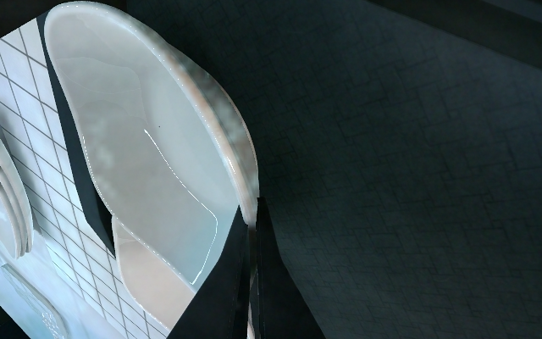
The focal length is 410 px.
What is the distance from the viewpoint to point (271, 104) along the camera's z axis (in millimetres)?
179

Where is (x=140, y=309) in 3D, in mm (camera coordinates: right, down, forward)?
(-143, 153, 447)

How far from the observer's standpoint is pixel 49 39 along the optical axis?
0.553 feet

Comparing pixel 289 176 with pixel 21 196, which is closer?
pixel 289 176

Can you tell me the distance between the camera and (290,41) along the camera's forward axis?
0.157 m

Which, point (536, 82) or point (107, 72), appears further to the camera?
point (107, 72)

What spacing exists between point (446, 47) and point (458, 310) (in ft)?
0.362

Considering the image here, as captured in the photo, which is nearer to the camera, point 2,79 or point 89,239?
point 2,79

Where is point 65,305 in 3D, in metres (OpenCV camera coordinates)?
(-0.346, 0.229, 0.690)

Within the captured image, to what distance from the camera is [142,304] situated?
319mm

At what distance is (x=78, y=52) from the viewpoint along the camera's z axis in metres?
0.173

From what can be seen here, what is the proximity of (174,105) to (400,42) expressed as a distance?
100 millimetres

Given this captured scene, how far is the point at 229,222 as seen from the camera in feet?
0.623

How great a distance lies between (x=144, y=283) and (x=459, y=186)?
251 millimetres

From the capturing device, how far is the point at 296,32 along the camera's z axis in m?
0.153

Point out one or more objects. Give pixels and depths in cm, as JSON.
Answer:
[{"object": "translucent flat slab", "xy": [41, 303], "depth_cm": 75.2}, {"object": "white dish", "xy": [177, 115], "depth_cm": 18.6}, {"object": "plate", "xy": [15, 185], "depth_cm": 44.1}]

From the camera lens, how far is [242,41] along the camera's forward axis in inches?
6.75

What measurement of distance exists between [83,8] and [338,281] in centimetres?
16.6
